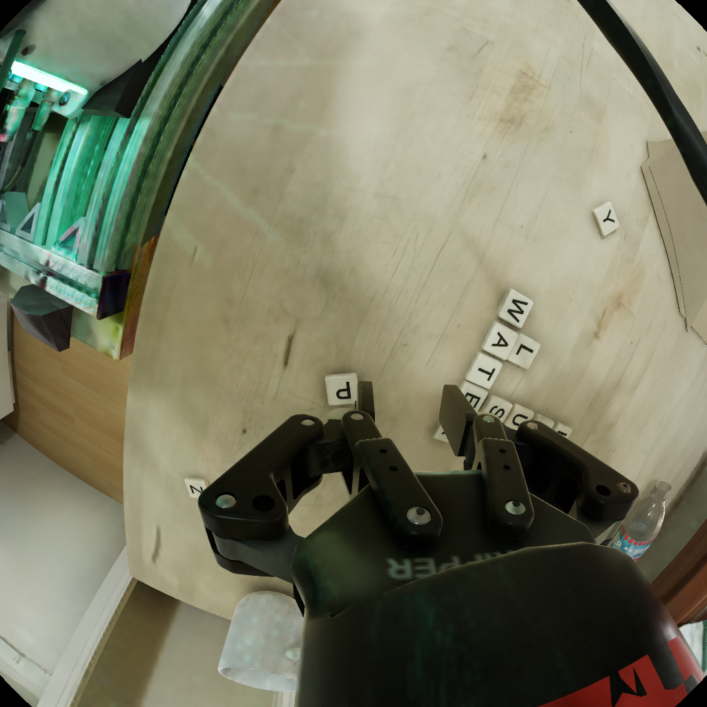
offset to the letter tile at pixel [493, 344], gripper frame = right by 5.8 cm, then up by 2.3 cm, then forward by 2.6 cm
depth reading for pixel [380, 357] = 19.6 cm
L/R offset from the gripper to pixel [194, 174] = left by 12.3 cm
gripper approach offset of pixel [402, 288] = 3.0 cm
